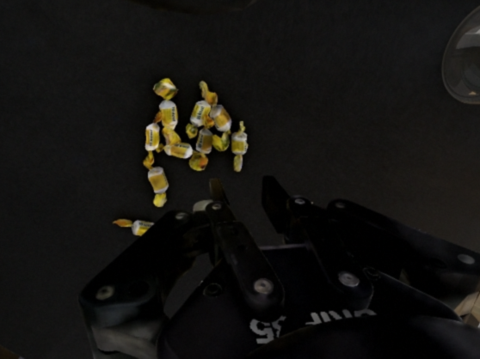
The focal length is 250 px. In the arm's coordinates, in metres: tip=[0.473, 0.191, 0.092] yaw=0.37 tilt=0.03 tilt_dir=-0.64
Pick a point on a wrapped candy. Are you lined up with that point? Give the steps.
Wrapped candy: pixel (206, 145)
Going straight down, the gripper lands at: (224, 153)
Error right in the image: about -0.020 m
Error up in the image: about 0.013 m
Image right, in the arm's axes = (cos(yaw), sin(yaw)) = (cos(0.37), sin(0.37)) = (0.932, 0.362)
Image up, in the arm's axes = (-sin(yaw), cos(yaw)) = (-0.362, 0.932)
Move = error right * image right + error up * image up = -0.020 * (0.932, 0.362) + 0.013 * (-0.362, 0.932) = (-0.023, 0.005) m
Target = tip + move = (0.473, 0.191) + (-0.023, 0.005) = (0.450, 0.196) m
Length of the move = sqrt((-0.023)^2 + 0.005^2) = 0.024 m
Lined up (within 0.02 m)? 0.024 >= 0.02, so no
